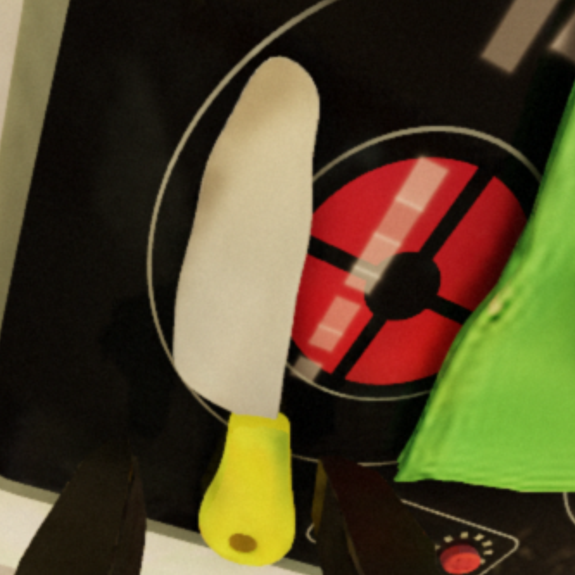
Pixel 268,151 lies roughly 75 millimeters from the fingertips.
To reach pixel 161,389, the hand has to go left.
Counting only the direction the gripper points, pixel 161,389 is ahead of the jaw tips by 13 millimeters.
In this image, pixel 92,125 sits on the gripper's left.
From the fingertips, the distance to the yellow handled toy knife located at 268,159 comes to 73 millimeters.
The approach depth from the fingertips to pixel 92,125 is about 14 millimeters.
